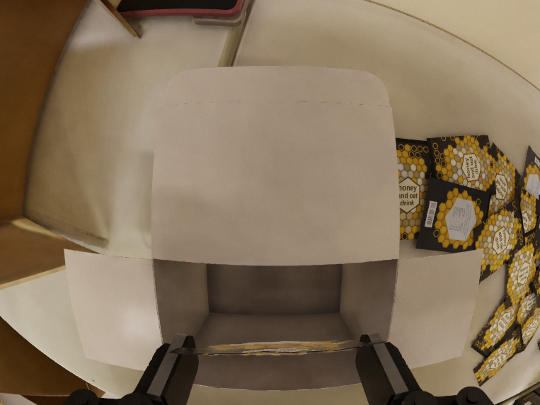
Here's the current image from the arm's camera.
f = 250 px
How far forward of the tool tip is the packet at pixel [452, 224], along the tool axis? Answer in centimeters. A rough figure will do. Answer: 13
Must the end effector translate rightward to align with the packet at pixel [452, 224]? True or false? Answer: True.
